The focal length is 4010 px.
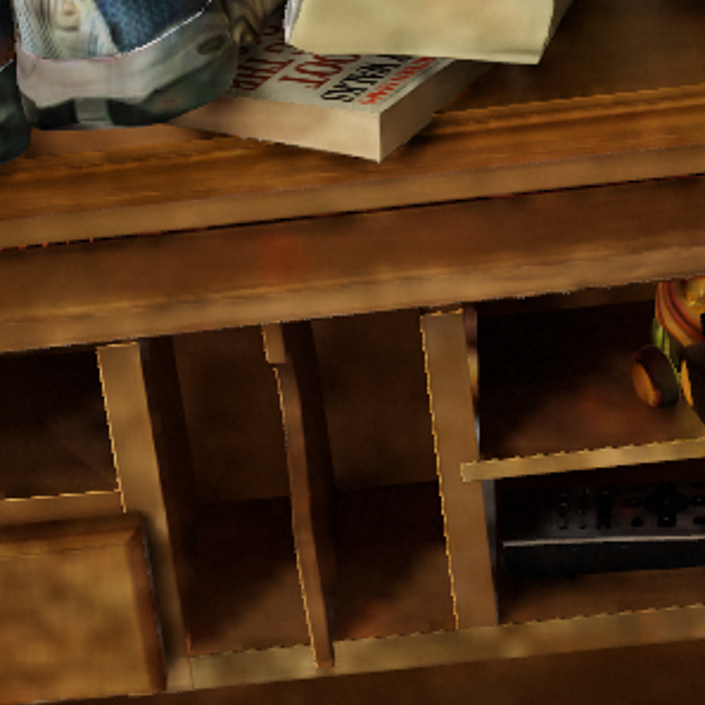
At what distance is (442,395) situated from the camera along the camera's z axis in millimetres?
1715

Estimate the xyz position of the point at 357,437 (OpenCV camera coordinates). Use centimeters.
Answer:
(0.2, 4.0, 188.3)

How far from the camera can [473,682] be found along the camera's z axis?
76.50 inches

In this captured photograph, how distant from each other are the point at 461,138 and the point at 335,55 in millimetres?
69

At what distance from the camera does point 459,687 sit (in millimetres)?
1944

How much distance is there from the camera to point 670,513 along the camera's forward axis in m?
1.787

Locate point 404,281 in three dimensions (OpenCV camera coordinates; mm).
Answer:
(21, -29, 1625)

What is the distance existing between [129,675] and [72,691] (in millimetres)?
27

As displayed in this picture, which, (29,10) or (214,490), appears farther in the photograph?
(214,490)

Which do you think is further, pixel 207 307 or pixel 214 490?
pixel 214 490

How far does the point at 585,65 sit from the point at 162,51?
18.0cm

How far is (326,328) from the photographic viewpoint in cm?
185.7

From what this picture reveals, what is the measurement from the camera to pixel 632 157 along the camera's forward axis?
1.632m

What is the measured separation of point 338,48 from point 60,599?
0.951 ft

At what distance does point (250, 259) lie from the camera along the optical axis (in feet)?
5.372

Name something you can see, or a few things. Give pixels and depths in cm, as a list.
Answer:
- wooden furniture (350, 248): 163.5 cm

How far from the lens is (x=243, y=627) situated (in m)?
1.793
